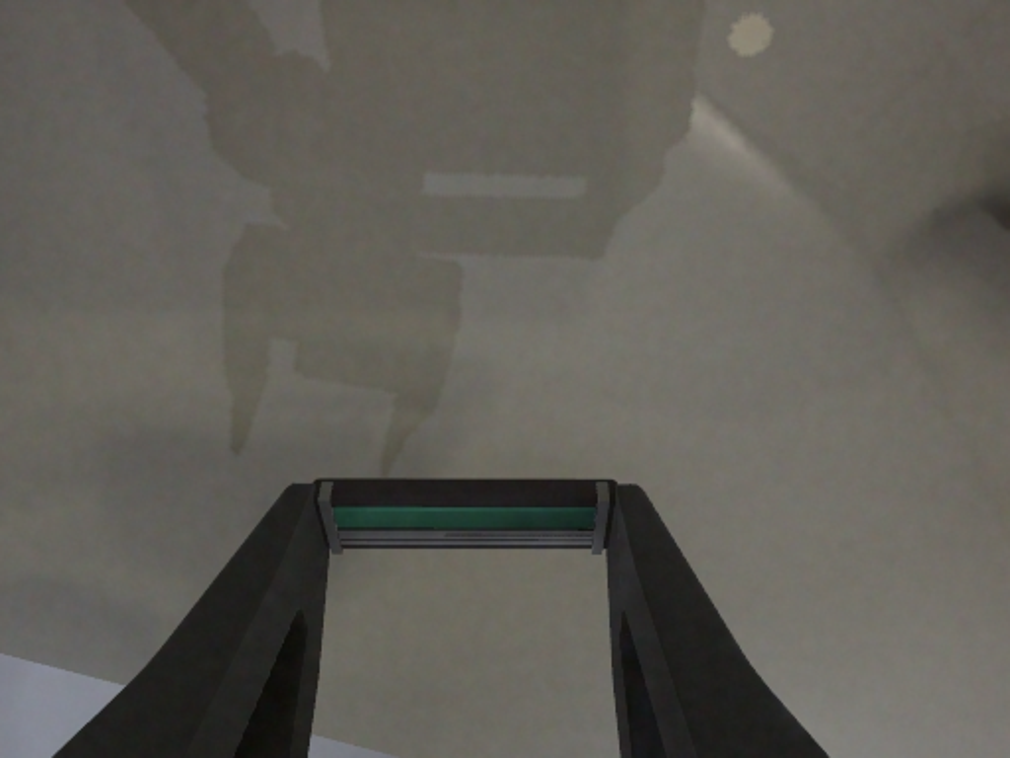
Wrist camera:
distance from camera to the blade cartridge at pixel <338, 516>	10.5 cm
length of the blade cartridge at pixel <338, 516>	3.7 cm
